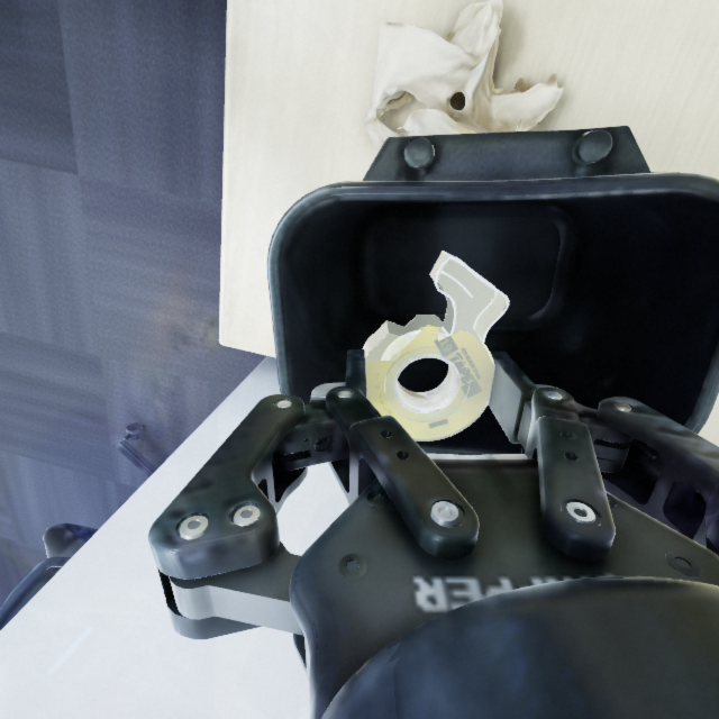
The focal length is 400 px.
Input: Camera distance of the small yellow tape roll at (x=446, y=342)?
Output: I'd say 154 millimeters.
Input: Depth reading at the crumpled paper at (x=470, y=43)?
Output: Roughly 227 millimeters from the viewpoint.
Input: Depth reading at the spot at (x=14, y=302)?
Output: Around 1421 millimeters.
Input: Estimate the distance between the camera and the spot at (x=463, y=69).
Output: 226 millimeters.
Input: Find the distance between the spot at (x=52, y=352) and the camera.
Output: It's roughly 1483 millimeters from the lens.
